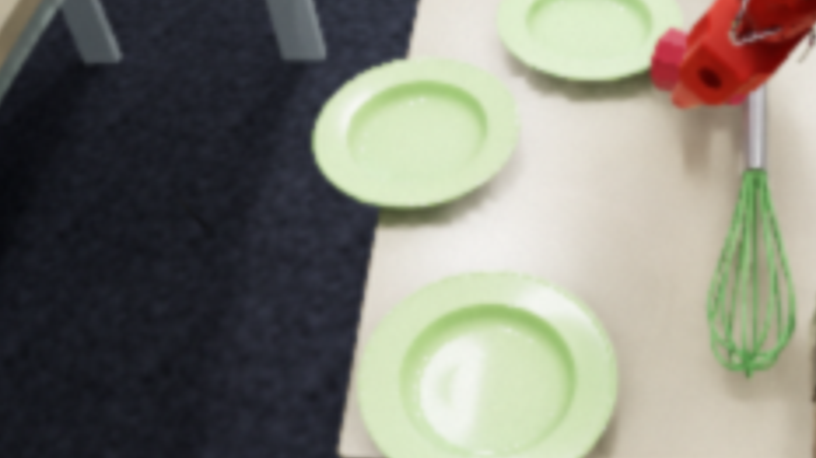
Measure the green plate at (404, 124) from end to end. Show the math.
True span ≈ 12.6 cm
Edges: (316, 131), (520, 131)
Apparent span = 520 - 316 = 204 px
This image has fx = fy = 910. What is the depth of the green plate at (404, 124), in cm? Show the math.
Depth = focal length · true span / apparent span = 910 · 12.6 / 204 = 56.2 cm
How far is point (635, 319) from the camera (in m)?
0.469
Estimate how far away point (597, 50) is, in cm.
60.5
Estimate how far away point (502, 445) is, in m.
0.427
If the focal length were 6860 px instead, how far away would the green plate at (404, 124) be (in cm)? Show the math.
Depth = focal length · true span / apparent span = 6860 · 12.6 / 204 = 423.7 cm
